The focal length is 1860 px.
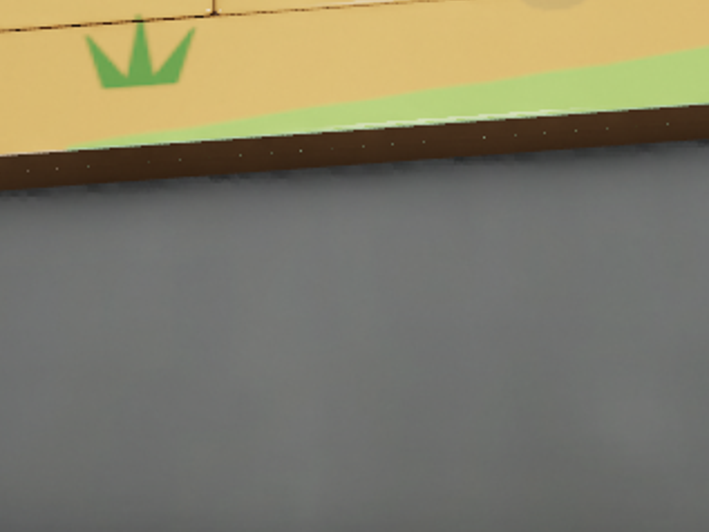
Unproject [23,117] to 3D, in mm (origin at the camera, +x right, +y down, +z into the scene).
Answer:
(-23, -10, 133)

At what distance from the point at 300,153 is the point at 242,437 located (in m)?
0.02

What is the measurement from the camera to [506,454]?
0.409 ft

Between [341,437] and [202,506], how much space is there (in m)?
0.01

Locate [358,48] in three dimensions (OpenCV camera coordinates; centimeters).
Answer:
(0.0, -1.6, 13.4)

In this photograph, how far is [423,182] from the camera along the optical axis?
13.5 cm

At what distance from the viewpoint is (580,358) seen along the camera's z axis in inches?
5.02

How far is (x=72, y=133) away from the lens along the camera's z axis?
0.13 m

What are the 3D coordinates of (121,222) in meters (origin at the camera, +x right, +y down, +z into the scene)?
(-0.017, -0.003, 0.135)

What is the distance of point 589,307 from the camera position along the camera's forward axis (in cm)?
12.9

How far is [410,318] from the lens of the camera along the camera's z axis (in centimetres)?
13.0

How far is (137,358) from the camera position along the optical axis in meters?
0.13

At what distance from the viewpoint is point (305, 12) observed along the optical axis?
13.5cm

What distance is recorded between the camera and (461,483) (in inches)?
4.88
